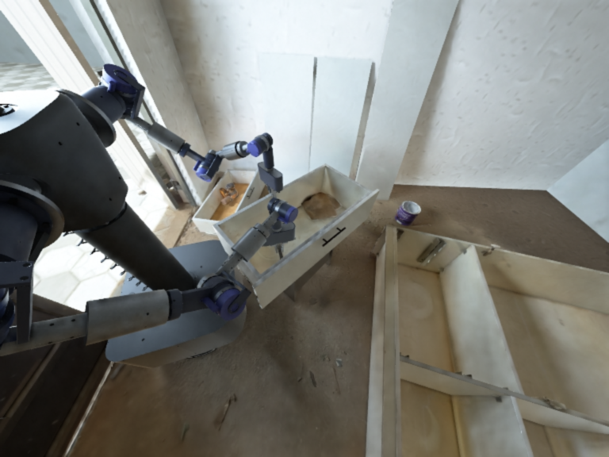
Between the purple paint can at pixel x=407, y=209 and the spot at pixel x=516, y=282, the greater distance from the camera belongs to the purple paint can at pixel x=407, y=209.
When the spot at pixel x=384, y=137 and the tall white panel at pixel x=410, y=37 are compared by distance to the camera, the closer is the tall white panel at pixel x=410, y=37.
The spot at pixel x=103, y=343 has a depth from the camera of one hundred fourteen centimetres.
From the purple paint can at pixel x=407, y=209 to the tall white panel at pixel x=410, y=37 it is one hundred thirty-four centimetres.
